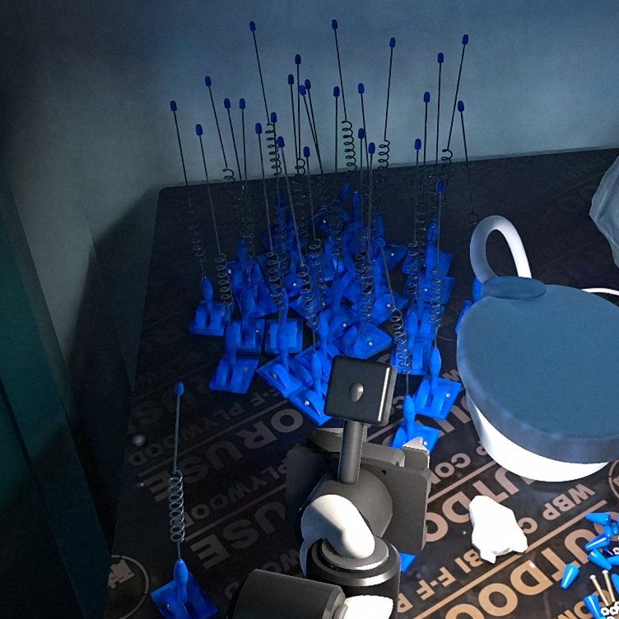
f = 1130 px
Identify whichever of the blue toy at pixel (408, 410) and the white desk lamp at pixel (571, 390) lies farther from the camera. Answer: blue toy
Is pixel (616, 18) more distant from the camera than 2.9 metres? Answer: No.
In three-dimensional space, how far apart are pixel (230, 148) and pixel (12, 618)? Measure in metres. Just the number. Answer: 0.571
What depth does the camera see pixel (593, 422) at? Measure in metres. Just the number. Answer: 0.556
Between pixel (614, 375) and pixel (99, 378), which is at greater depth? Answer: pixel (99, 378)
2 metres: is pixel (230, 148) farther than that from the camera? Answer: No.
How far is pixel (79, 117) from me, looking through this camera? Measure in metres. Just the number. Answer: 1.236
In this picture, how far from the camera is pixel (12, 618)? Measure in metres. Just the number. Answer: 1.246
